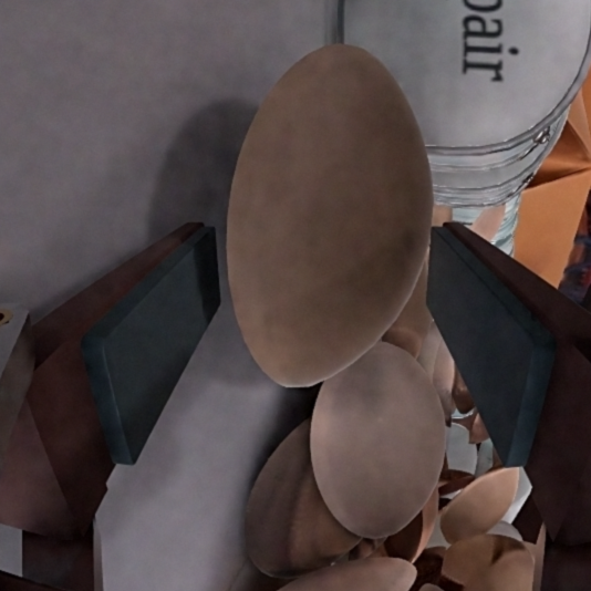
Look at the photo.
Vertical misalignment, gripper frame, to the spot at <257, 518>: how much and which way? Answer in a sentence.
The gripper's vertical error to the spot at <257, 518>, expressed in its own frame, is 10.1 centimetres down.
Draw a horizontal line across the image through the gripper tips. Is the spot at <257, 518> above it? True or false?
False.
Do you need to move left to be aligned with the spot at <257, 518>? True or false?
True
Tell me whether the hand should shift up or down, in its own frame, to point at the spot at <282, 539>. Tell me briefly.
Go down.
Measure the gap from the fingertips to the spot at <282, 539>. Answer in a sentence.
From the fingertips, the distance to the spot at <282, 539> comes to 11.3 centimetres.
